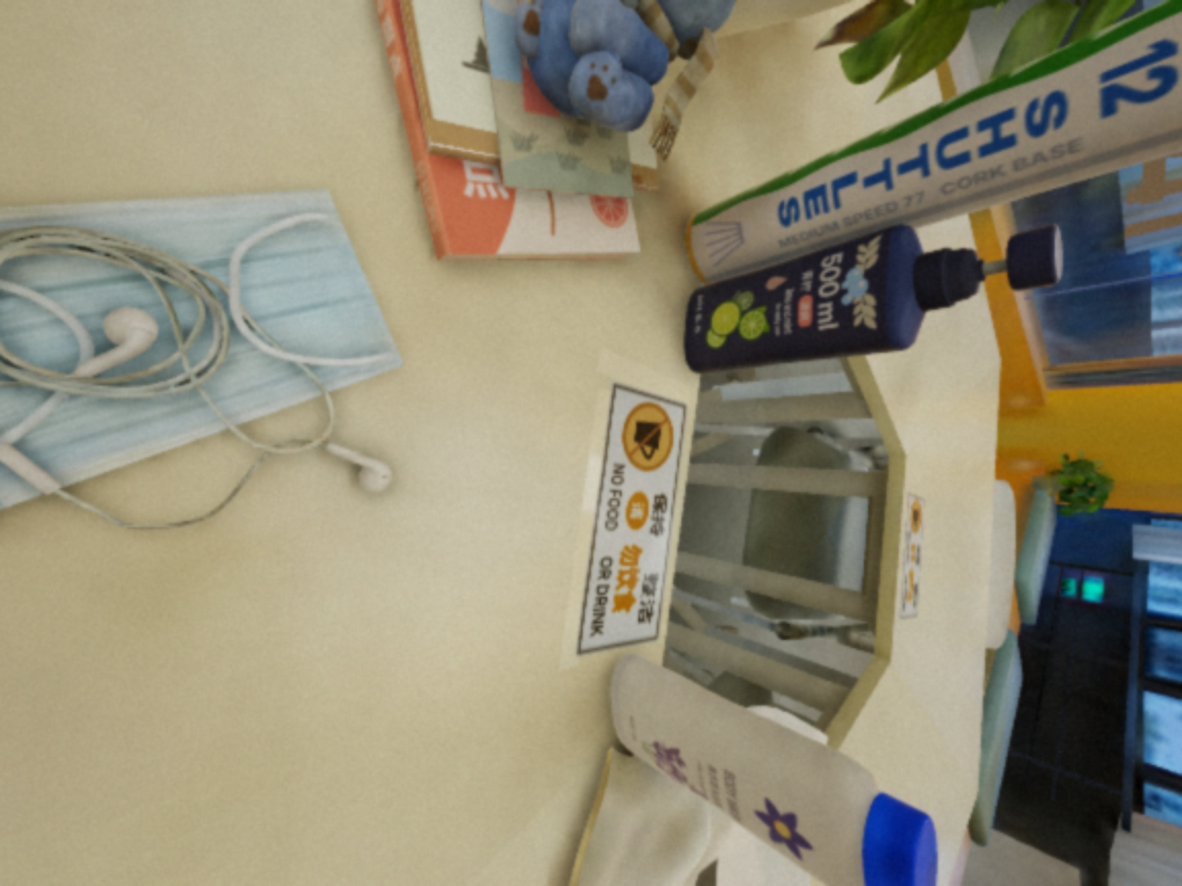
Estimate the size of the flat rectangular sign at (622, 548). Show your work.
True span ≈ 22.0 cm
Opposite edges: (609, 649), (646, 367)
Span in the image = sqrt((646 - 609)^2 + (649 - 367)^2) = 284 px
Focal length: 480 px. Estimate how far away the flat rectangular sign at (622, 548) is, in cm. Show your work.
Distance = focal length * true span / span in the image = 480 * 22.0 / 284 = 37.2 cm
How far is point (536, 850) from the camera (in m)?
0.324
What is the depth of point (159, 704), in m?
0.202
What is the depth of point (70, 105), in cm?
18.5
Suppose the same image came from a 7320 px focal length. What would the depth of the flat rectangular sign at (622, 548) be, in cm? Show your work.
Distance = focal length * true span / span in the image = 7320 * 22.0 / 284 = 567.0 cm
